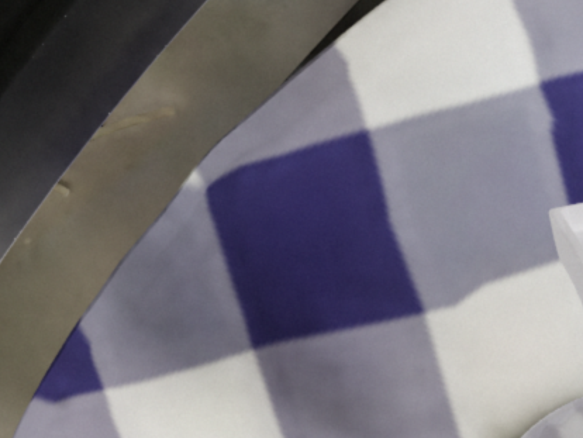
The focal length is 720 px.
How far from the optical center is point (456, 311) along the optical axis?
0.537 ft

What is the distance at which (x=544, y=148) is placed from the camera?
0.158 m

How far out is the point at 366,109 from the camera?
0.530ft

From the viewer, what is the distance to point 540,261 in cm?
16.0

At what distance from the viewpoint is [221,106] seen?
91.6cm

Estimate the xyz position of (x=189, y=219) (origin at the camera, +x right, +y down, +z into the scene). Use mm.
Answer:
(-24, 0, 171)

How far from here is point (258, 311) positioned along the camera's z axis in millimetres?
170

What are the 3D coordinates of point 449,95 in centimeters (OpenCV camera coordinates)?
(3.6, -2.8, 16.0)

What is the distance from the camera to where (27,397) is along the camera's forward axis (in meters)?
0.984

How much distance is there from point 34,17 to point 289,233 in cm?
14.1

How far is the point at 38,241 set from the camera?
3.158 feet

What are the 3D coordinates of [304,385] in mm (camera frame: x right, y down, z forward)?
(2, 39, 170)

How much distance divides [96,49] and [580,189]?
146 mm

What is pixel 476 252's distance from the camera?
16.2 centimetres
